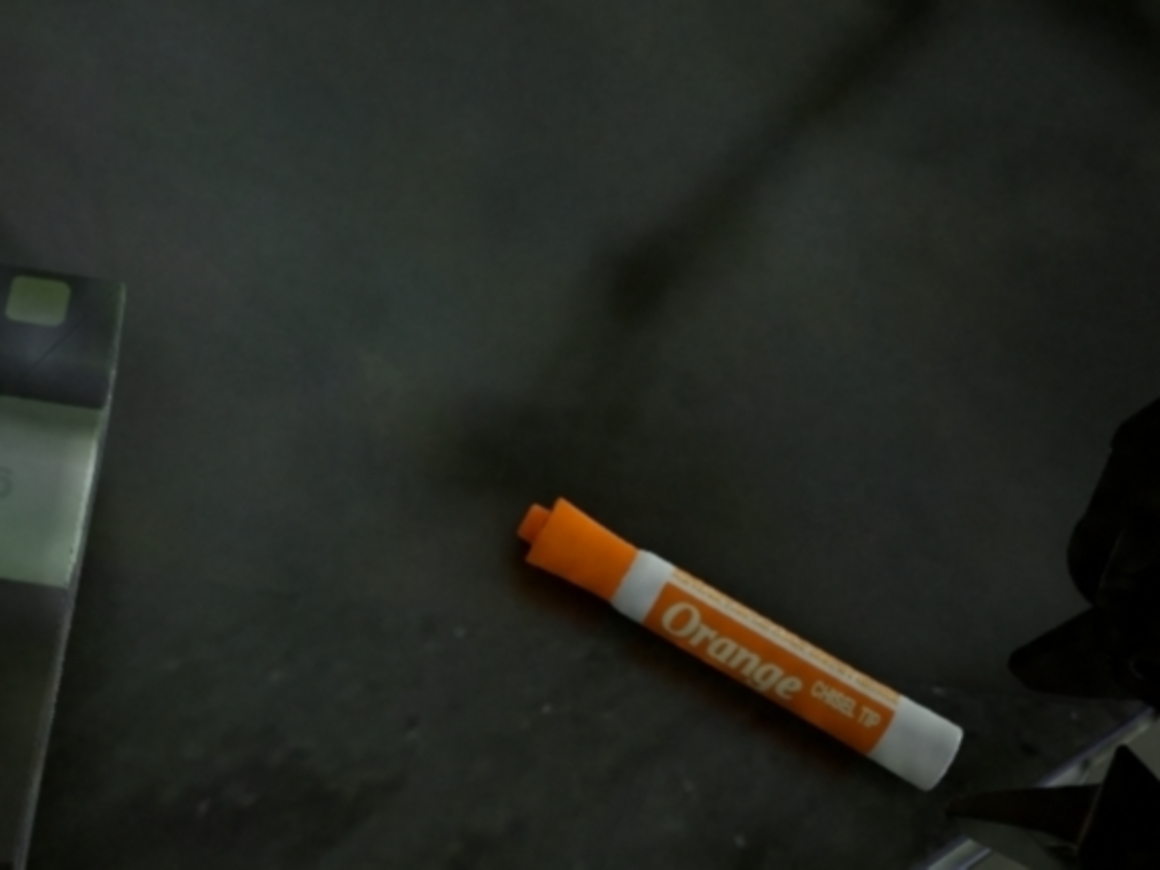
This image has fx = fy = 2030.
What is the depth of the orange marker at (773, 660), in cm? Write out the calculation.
Physical size ≈ 9.0 cm
Edge pixels: (626, 575), (950, 764)
Size in pixels = √((950 − 626)² + (764 − 575)²) = 375 px
Depth = focal length × physical size ÷ size in pixels = 2030 × 9.0 ÷ 375 = 48.7 cm
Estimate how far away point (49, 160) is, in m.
0.554
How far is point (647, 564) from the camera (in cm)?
50.5
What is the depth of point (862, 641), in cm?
52.4
